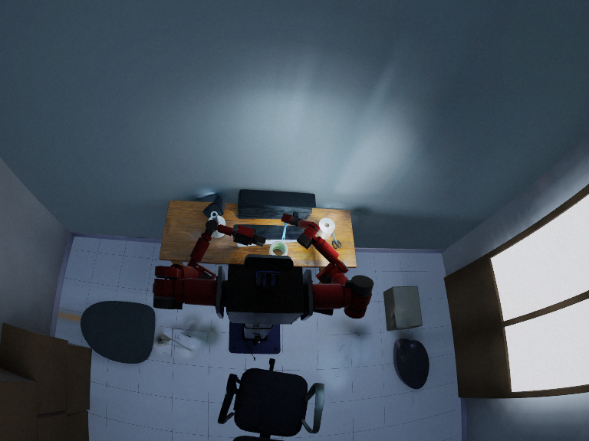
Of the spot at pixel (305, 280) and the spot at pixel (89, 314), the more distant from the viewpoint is the spot at pixel (89, 314).
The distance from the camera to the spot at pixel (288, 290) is 3 feet.
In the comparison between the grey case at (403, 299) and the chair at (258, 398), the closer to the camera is the chair.
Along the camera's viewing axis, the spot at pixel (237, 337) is 7 feet out.
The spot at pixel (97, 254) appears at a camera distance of 8 feet.
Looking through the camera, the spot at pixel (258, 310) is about 3 feet away.
